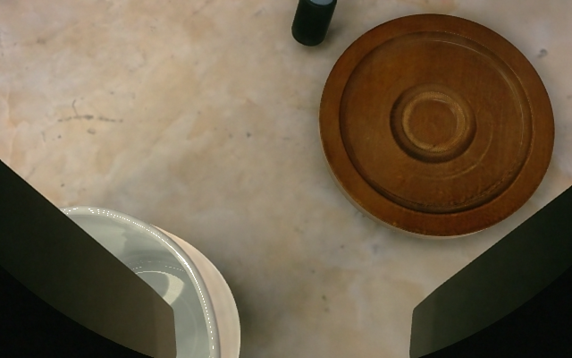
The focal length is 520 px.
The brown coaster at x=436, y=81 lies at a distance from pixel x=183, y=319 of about 164 mm.
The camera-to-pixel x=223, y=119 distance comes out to 259 mm.
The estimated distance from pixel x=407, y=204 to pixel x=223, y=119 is 99 mm.
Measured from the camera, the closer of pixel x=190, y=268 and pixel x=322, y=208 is pixel x=190, y=268.
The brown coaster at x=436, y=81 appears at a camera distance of 253 mm.
